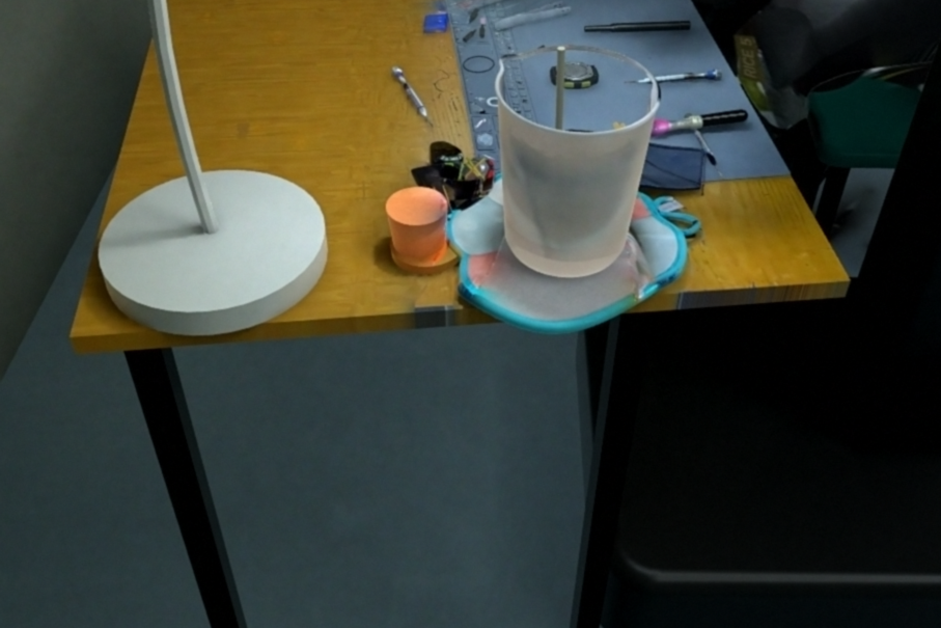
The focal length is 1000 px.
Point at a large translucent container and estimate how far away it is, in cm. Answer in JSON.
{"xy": [584, 192], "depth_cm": 71.7}
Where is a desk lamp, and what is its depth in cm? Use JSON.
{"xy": [161, 268], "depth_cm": 74.9}
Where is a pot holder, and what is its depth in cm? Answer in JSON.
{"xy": [545, 312], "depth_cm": 75.2}
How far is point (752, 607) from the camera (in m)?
1.242
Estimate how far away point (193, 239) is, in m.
0.771
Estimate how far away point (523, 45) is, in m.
1.075
